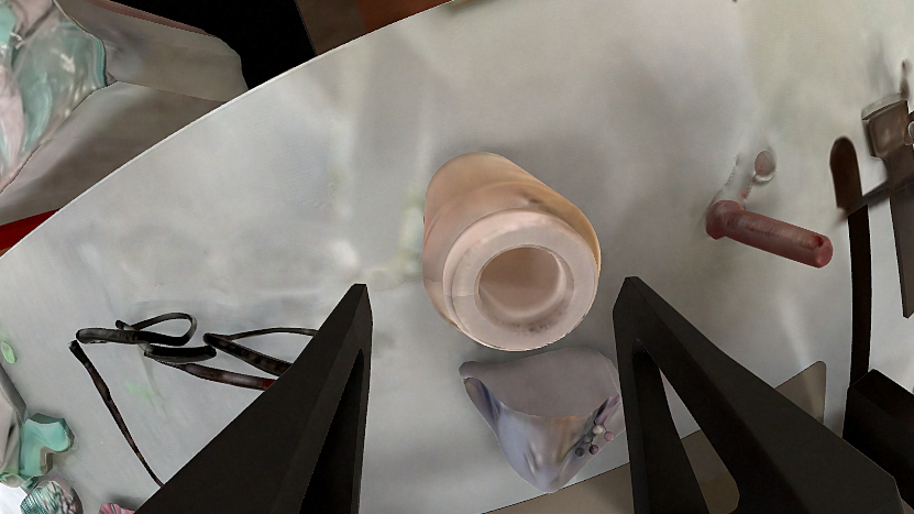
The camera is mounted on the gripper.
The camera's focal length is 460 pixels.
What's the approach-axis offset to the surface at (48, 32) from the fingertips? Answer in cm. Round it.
19 cm
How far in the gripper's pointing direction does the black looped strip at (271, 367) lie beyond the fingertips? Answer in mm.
14 mm
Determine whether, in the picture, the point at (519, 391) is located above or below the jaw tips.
below
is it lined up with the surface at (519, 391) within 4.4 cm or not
no
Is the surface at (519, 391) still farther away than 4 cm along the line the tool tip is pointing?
no
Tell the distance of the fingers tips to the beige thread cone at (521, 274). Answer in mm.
9 mm
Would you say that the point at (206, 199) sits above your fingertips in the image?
yes
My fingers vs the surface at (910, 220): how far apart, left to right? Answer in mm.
289 mm to the right
